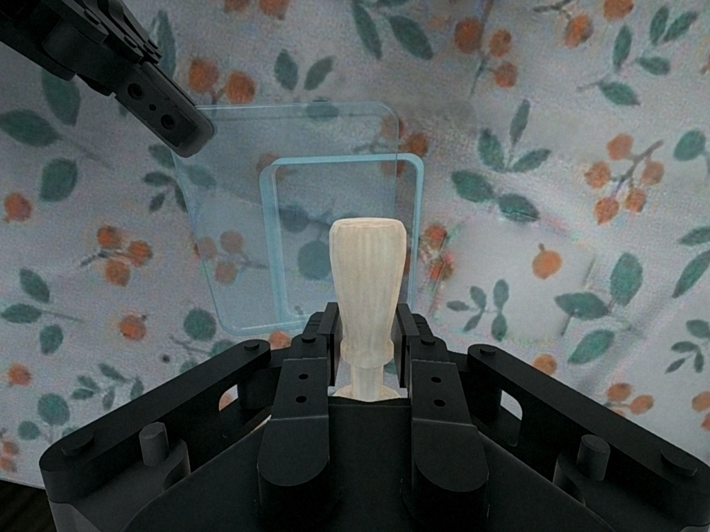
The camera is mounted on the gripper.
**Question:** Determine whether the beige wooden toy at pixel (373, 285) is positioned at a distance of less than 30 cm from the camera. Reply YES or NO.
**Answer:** YES

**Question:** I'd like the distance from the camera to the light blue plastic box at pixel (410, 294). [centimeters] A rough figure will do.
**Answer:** 29 cm

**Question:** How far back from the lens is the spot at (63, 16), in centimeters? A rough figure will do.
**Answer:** 11 cm

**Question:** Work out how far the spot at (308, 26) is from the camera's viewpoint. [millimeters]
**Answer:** 239 mm

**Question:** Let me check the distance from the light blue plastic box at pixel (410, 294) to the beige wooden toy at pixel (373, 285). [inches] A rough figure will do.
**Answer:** 7 in

